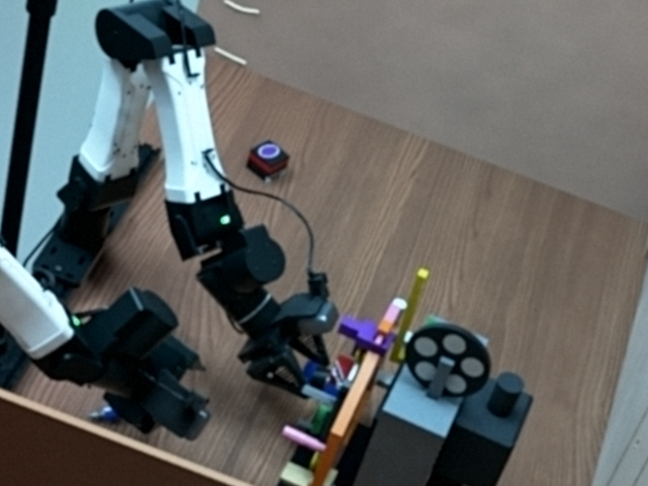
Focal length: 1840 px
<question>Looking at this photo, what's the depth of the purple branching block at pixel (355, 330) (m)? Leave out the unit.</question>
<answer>2.20</answer>
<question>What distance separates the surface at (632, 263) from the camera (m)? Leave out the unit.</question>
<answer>2.84</answer>
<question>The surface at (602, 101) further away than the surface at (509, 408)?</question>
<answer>yep</answer>
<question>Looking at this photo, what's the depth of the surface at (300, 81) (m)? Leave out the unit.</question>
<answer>2.95</answer>
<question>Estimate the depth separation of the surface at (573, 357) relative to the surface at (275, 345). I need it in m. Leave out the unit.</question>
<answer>0.38</answer>
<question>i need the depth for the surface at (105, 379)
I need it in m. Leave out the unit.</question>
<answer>2.12</answer>
